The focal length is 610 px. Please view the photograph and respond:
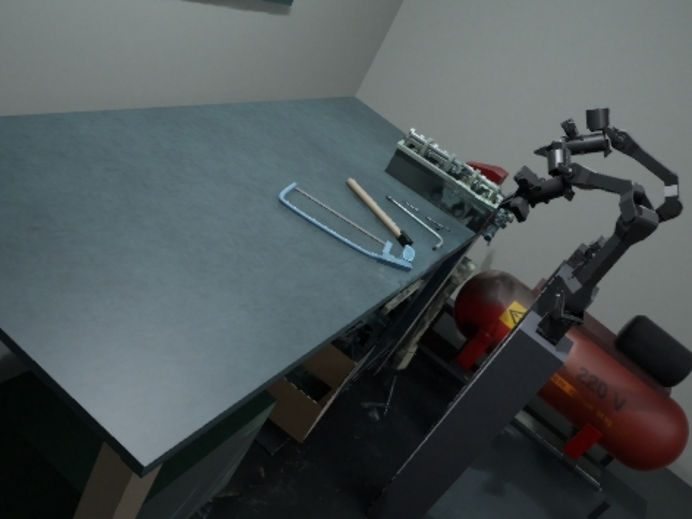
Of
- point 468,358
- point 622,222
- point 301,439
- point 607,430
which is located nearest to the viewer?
point 622,222

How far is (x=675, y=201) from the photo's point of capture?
1.76 meters

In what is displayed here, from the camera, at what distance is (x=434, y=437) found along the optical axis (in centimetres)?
174.7

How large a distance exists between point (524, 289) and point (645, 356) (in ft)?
1.77

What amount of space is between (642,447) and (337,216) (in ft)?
5.42

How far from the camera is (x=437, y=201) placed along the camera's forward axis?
1.90m

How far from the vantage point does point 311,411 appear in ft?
5.54

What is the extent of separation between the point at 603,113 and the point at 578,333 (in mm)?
1000

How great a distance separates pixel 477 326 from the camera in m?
2.53

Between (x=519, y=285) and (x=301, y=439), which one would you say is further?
(x=519, y=285)

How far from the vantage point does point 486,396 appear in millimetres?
1631

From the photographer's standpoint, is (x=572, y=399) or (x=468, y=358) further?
(x=468, y=358)

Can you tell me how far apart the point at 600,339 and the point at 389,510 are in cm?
116.0

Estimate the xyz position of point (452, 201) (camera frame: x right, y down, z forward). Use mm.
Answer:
(327, -178, 1886)

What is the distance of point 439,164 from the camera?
1901 mm

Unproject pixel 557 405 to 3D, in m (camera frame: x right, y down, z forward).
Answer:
(0.876, 0.603, 2.473)

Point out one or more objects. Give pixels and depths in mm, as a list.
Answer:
- blue hacksaw (398, 263): 1469 mm
- air compressor (617, 371): 2399 mm

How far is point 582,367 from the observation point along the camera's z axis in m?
2.40
